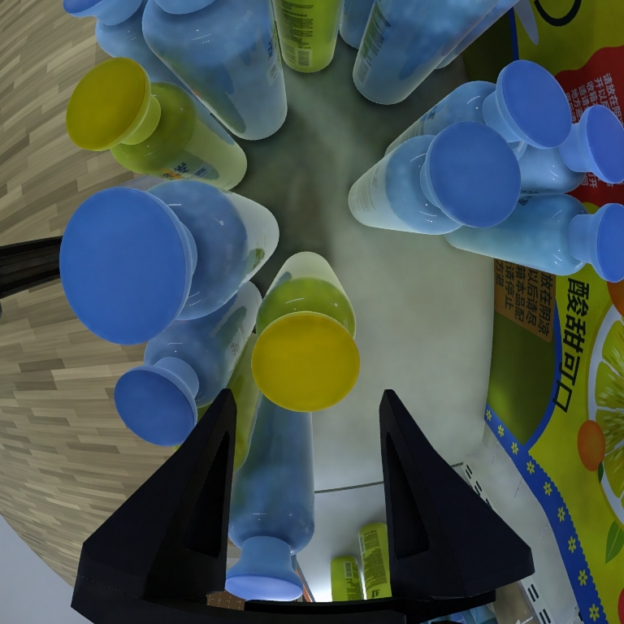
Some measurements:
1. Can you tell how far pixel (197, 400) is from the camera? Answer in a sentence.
In camera coordinates, pixel (197, 400) has a depth of 15.2 centimeters.
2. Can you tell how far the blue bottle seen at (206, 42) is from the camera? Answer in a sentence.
In camera coordinates, the blue bottle seen at (206, 42) has a depth of 8.8 centimeters.
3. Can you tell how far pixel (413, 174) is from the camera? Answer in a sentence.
In camera coordinates, pixel (413, 174) has a depth of 12.2 centimeters.
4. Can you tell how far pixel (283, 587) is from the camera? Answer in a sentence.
In camera coordinates, pixel (283, 587) has a depth of 12.1 centimeters.
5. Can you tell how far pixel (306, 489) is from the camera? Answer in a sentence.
In camera coordinates, pixel (306, 489) has a depth of 18.5 centimeters.
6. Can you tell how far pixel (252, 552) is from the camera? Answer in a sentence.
In camera coordinates, pixel (252, 552) has a depth of 13.8 centimeters.
